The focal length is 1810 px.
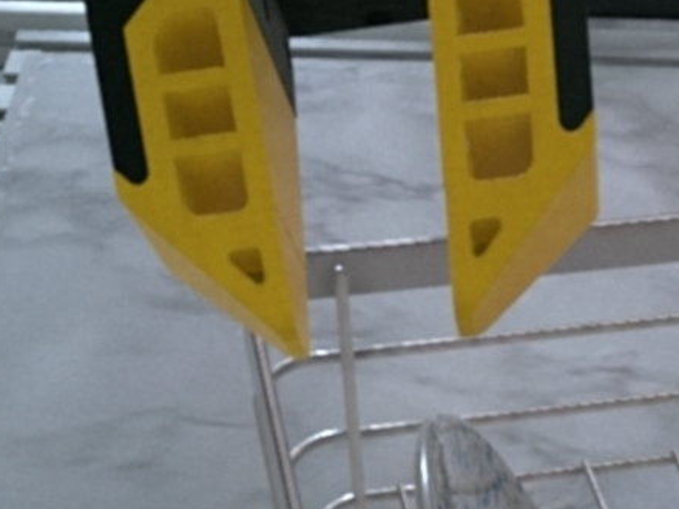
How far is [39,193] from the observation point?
73.1 cm

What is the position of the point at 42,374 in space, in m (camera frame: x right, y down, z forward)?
(-0.103, 0.042, 0.642)

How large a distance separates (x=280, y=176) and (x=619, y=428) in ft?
1.100

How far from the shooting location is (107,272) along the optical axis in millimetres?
689

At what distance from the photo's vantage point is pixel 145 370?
643 mm

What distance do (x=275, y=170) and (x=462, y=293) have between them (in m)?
0.038

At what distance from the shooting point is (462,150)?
0.292 m

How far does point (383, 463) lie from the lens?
604 mm

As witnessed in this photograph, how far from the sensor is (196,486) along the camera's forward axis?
1.954 ft

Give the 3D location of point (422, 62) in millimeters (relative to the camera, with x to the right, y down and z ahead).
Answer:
(37, -86, 816)

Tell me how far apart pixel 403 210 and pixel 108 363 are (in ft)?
0.468

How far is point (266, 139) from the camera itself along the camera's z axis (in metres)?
0.299

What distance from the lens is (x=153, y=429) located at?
2.028ft

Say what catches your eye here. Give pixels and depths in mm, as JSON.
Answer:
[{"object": "metal wire dish rack", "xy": [621, 235], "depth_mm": 515}]

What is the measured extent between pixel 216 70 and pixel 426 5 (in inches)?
2.75
